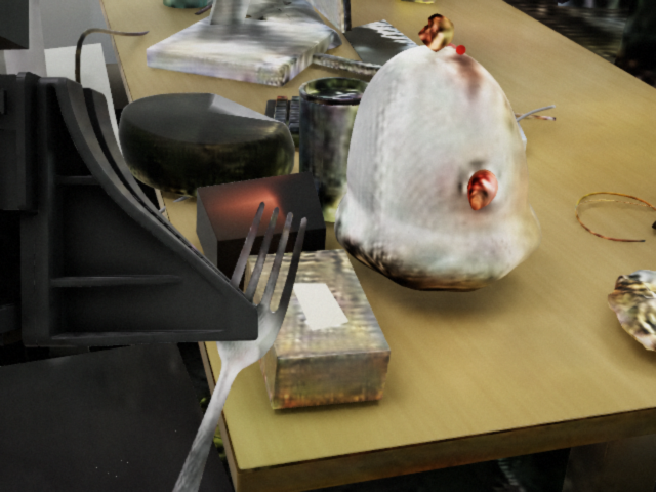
Give me the depth of the fork near <192, 469>.

I'd estimate 36.9 cm.

Which sits closer to the camera, point <166, 144> or point <468, 407>, in this frame?

Point <468, 407> is in front.

In three-dimensional space, how far apart are the fork near <192, 469> and point <563, 333>?

About 49.9 cm apart.

Give me the range from the camera to point <403, 38>.

About 159.8 cm from the camera.

Pick the farther one: point <563, 333> or point <147, 81>.

I think point <147, 81>.

distance from point <147, 81> to point <468, 407>?

That's roughly 83.2 cm.

Point <141, 417> — depth?

71.6 cm or so.

depth from camera for point <628, 375>

It's about 74.6 cm away.

